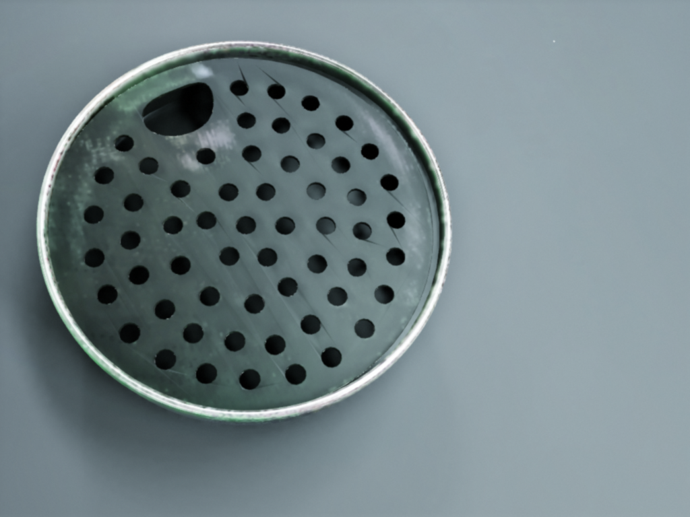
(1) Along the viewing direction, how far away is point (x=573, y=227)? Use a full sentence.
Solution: The photo places point (x=573, y=227) at a depth of 0.219 m.
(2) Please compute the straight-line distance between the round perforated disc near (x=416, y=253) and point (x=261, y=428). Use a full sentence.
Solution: Between the round perforated disc near (x=416, y=253) and point (x=261, y=428), the distance is 0.058 m.
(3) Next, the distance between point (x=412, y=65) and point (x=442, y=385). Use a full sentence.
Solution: distance from point (x=412, y=65) to point (x=442, y=385) is roughly 0.096 m
